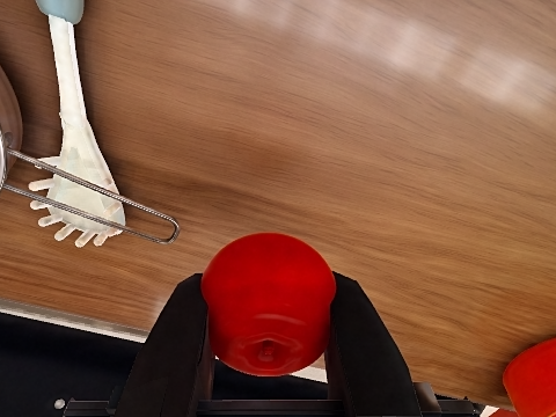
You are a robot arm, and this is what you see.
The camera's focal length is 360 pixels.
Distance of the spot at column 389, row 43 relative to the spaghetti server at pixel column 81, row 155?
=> 131 mm
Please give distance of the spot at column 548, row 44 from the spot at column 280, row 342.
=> 146 mm
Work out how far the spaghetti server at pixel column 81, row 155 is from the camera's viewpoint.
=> 146 mm
